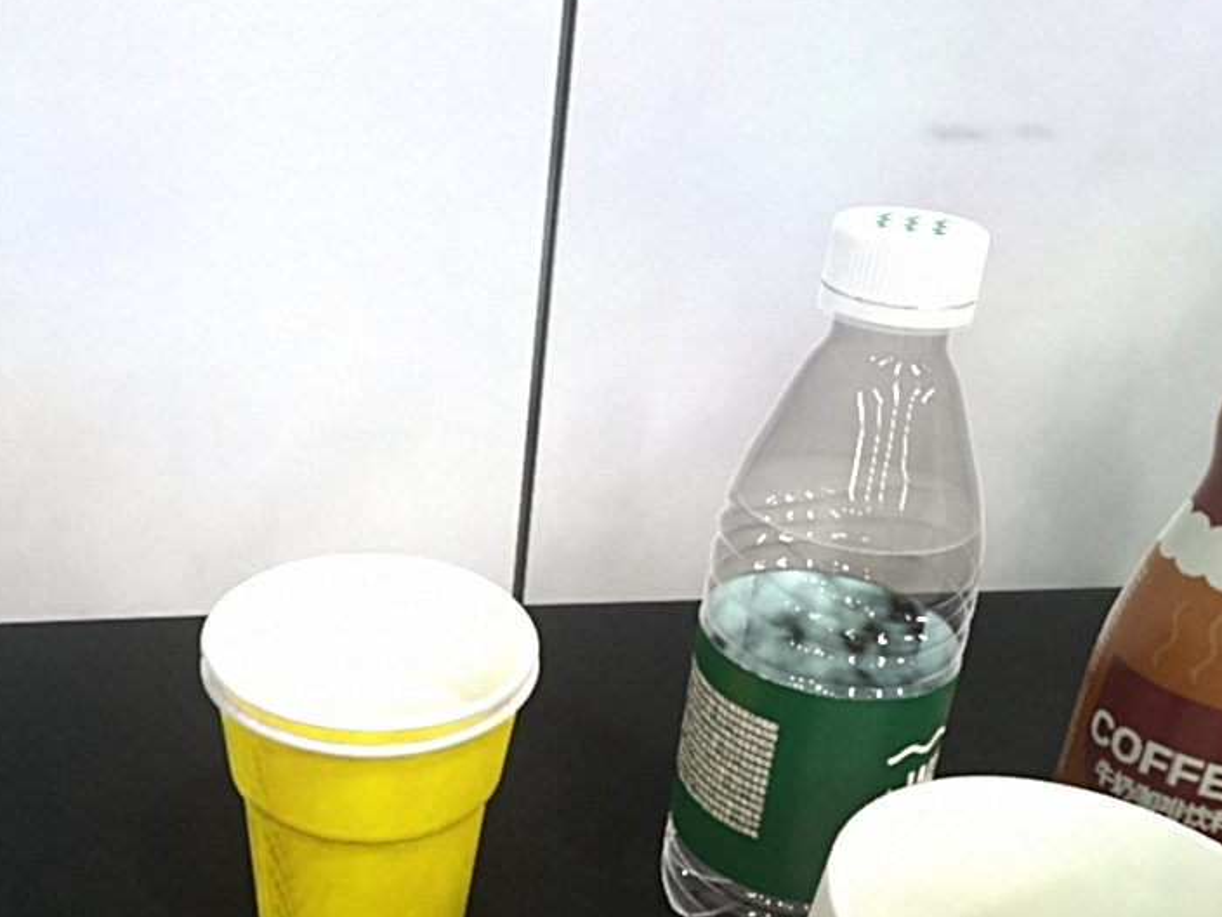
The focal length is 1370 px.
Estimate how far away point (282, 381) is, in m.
0.452
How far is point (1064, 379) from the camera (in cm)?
49.9
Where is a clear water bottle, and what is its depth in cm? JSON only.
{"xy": [834, 671], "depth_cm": 29.5}
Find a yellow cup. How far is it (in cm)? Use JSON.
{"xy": [412, 813], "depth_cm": 29.1}
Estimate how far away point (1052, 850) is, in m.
0.268
